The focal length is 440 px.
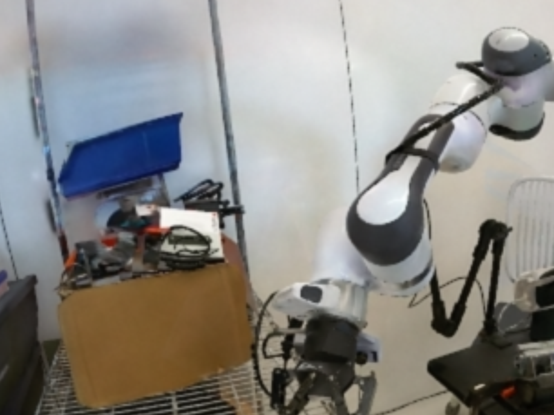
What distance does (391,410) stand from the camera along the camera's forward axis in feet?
5.492

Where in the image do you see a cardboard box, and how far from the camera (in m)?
(194,312), 0.800 m

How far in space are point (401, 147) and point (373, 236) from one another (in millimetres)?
140

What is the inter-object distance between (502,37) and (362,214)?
40.5 centimetres

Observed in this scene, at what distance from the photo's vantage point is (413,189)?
0.526 meters

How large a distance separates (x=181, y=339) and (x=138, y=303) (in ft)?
0.350

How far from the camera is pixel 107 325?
745 millimetres

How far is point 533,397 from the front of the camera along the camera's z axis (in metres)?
0.527

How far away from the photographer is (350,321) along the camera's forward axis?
0.571 m

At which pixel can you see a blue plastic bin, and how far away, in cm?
[95,153], 101.1 cm

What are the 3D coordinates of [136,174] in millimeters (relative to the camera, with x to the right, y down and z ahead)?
(-345, -85, 1053)

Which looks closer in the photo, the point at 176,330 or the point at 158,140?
the point at 176,330

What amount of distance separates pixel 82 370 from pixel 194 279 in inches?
10.82

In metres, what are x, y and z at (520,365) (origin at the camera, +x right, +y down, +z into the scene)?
(0.417, 0.249, 0.634)

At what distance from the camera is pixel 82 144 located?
100.1 cm

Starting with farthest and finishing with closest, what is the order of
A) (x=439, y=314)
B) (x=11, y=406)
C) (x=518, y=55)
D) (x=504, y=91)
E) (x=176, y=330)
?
(x=11, y=406) > (x=176, y=330) > (x=439, y=314) > (x=504, y=91) > (x=518, y=55)

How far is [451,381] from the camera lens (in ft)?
2.169

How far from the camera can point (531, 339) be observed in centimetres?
74.5

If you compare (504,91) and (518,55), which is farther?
(504,91)
